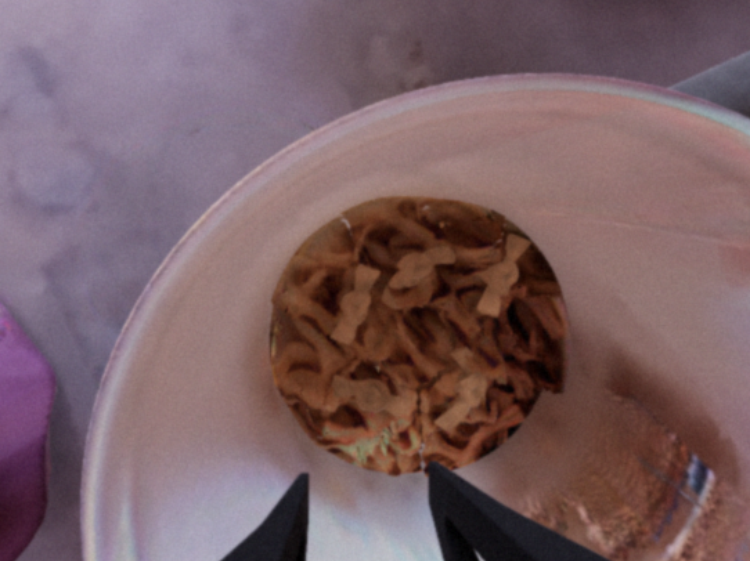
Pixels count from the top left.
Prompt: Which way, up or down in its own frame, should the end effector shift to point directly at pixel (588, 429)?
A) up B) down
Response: B

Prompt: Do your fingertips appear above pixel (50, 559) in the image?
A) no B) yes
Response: B

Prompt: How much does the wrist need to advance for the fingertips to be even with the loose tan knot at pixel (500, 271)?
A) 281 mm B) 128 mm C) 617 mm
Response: B

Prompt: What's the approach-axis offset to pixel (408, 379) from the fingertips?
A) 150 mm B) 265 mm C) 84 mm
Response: A

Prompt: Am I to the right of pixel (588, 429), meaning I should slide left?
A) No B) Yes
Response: A

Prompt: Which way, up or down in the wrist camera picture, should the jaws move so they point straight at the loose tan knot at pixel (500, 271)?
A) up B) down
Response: A

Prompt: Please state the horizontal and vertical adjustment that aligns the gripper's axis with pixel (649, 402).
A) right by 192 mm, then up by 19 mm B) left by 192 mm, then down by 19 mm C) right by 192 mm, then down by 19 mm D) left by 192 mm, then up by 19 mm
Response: C

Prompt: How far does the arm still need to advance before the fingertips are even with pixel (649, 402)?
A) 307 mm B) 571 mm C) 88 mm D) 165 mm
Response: C

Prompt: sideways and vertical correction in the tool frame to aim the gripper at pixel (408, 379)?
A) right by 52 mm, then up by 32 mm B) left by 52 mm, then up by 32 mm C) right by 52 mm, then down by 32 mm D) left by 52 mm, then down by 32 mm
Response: C

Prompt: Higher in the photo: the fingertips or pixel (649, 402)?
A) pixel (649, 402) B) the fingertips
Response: A

